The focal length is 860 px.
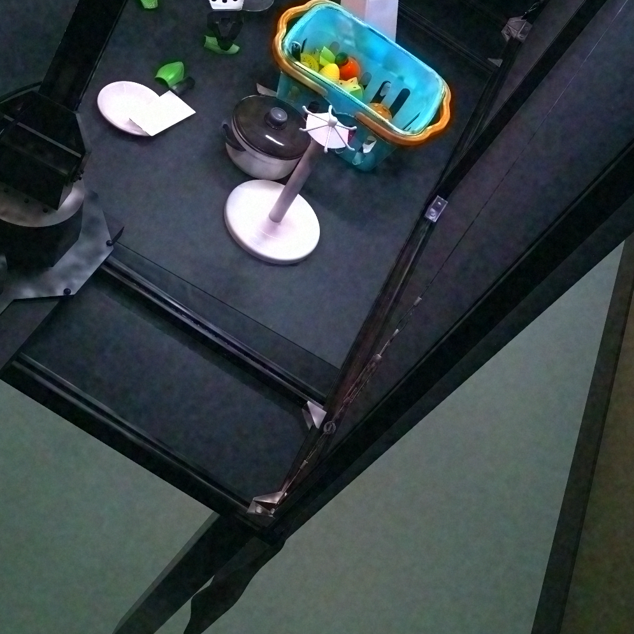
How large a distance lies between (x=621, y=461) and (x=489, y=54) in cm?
99.1

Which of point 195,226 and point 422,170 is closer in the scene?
point 195,226

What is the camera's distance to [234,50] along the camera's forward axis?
137.2 cm

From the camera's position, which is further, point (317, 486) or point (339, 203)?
point (339, 203)

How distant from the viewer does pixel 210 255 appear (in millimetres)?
1143

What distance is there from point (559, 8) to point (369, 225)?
0.54m

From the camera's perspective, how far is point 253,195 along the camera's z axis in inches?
47.66

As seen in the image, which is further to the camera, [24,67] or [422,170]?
[422,170]

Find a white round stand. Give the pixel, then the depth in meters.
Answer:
(290, 230), 1.202 meters

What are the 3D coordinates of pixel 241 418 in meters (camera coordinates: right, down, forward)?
(-0.090, 0.122, 1.032)

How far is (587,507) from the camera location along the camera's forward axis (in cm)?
204.1

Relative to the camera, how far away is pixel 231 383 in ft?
3.45

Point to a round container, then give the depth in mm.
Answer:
(260, 167), 1220 mm

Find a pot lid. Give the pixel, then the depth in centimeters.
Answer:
(277, 123), 121.0 centimeters

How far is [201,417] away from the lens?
1.01 metres

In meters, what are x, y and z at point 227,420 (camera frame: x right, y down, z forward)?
(-0.107, 0.123, 1.023)

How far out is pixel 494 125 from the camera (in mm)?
1208

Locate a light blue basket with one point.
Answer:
(365,40)

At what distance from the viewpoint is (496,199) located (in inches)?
37.66

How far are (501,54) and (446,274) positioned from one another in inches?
34.54

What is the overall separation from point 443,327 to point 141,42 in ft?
2.48
